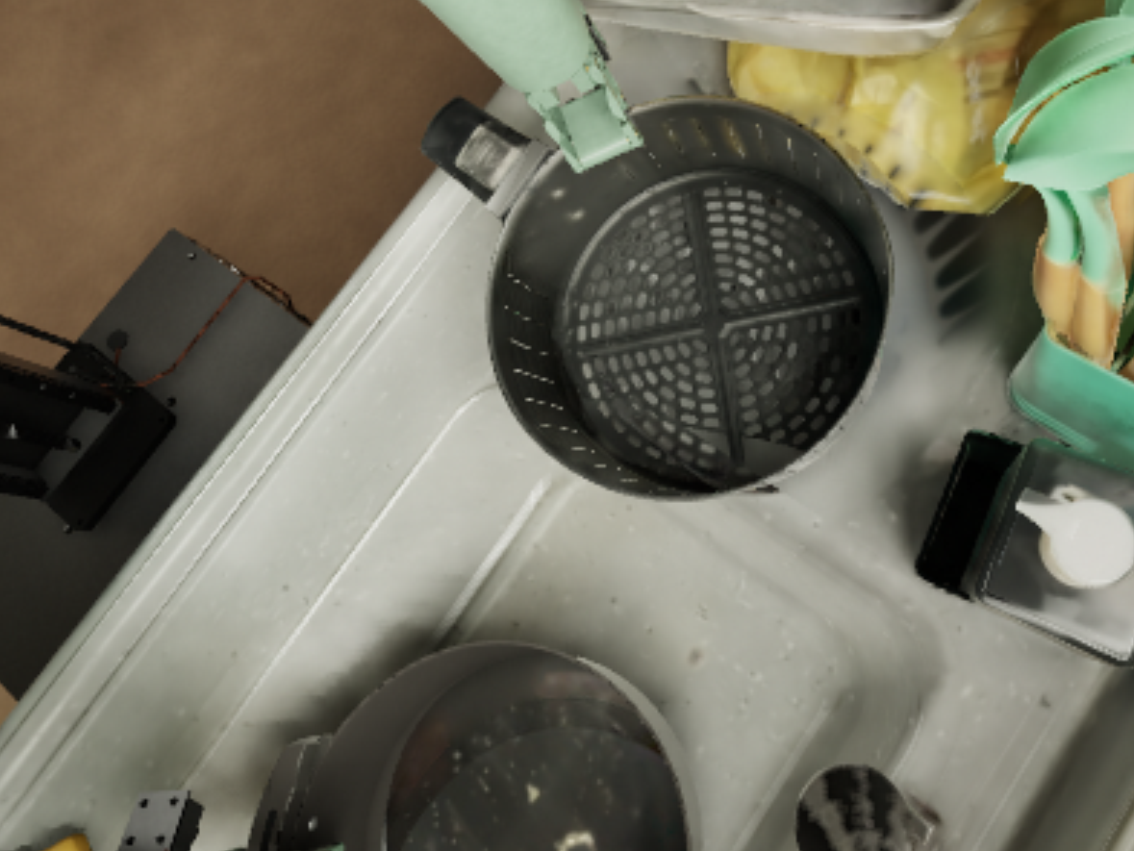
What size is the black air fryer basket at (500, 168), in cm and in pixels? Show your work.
Real span ≈ 24.0 cm
Edges: (485, 298), (890, 298)
Apparent span = 890 - 485 = 405 px
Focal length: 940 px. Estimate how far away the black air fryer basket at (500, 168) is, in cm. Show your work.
Distance from the camera = focal length · real span / apparent span = 940 · 24.0 / 405 = 55.7 cm
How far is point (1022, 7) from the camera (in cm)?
53.4
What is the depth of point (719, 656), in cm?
63.0
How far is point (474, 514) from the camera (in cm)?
65.9
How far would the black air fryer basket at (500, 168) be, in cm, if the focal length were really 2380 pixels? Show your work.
Distance from the camera = focal length · real span / apparent span = 2380 · 24.0 / 405 = 141.0 cm
